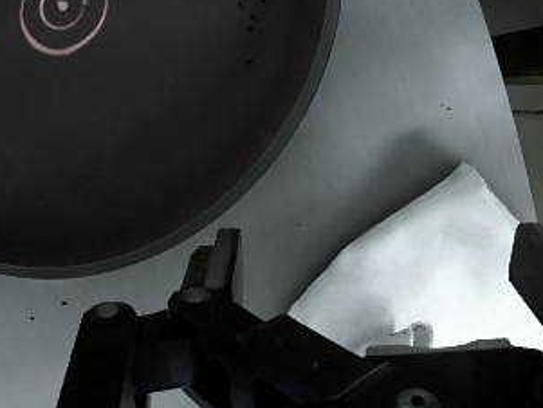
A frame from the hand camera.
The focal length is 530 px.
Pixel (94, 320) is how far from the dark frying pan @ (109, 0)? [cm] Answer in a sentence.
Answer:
I get 24.3 cm.
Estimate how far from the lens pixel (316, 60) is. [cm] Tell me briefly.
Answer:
Around 24.9 cm.
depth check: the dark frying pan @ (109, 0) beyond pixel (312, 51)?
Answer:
yep
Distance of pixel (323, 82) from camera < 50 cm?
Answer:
yep
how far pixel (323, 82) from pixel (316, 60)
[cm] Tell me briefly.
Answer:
Best guess: 6.1 cm.
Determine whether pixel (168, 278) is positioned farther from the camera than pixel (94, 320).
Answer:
yep
